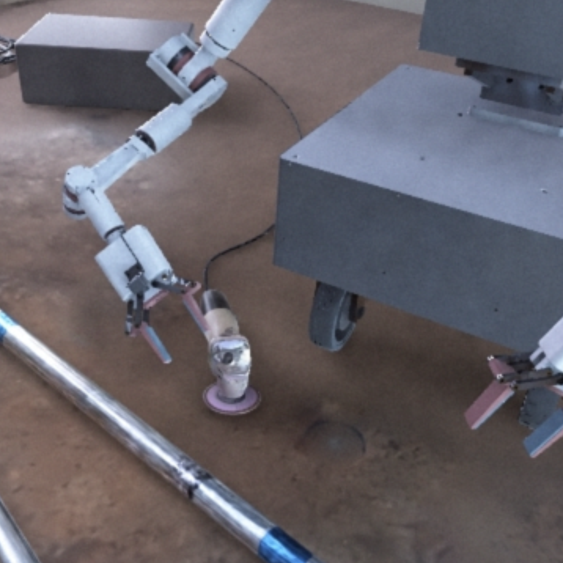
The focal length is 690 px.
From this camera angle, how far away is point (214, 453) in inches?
41.71

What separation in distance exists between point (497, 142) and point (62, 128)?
1348mm

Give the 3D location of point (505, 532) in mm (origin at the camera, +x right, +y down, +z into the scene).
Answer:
(314, 351, 976)

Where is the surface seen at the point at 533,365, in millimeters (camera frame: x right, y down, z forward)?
(256, 85, 699)

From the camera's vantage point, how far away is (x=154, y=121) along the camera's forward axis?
1.201m

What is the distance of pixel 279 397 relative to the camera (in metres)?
1.165

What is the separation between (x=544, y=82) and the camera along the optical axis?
940 mm

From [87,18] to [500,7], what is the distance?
174.6 centimetres

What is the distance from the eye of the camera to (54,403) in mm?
1124

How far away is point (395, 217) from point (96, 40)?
4.861 feet

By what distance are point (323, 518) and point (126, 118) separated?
1485 millimetres

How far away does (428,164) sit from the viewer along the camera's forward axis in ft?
3.411

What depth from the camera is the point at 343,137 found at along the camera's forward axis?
1103 mm

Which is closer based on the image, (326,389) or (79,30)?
(326,389)

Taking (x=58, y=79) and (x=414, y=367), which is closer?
(x=414, y=367)

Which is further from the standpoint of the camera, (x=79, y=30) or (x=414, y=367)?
(x=79, y=30)

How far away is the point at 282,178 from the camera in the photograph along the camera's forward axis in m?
1.041
